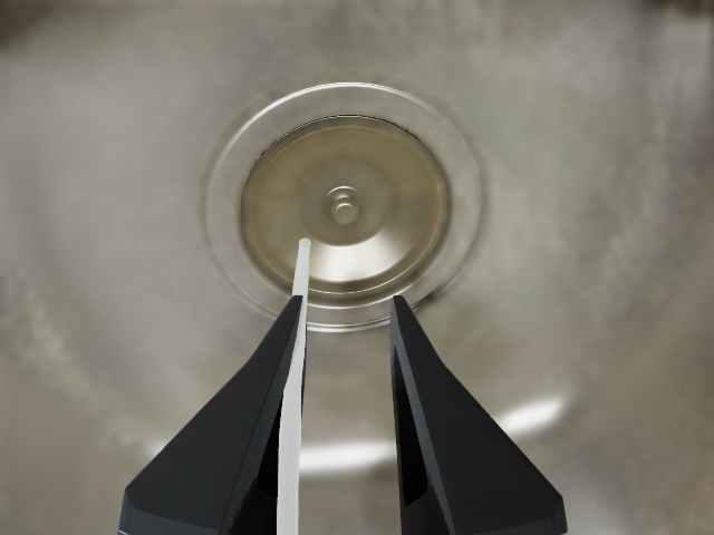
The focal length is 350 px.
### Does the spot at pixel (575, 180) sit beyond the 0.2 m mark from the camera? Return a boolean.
False

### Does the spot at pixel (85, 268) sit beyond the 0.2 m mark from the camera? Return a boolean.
False

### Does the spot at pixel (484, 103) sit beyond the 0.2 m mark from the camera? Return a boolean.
False

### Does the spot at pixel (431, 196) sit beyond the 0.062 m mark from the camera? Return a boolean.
True

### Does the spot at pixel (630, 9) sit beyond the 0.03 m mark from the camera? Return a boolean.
True

